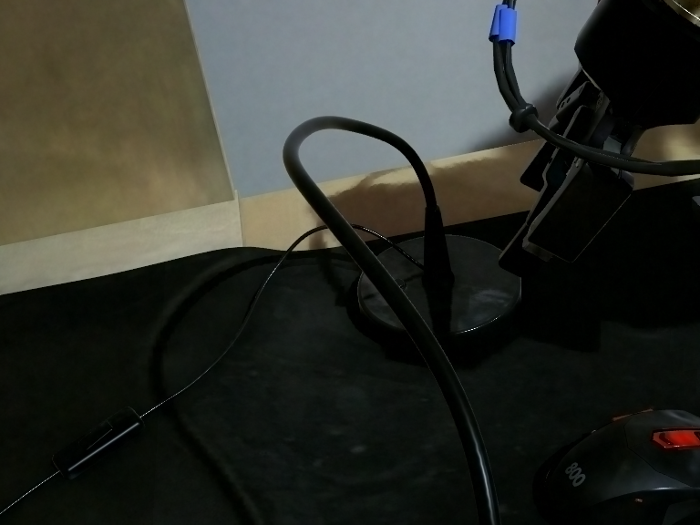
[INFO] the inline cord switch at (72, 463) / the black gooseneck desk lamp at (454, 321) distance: 26 centimeters.
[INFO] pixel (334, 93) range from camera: 114 centimeters.
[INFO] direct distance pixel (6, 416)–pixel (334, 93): 66 centimeters.
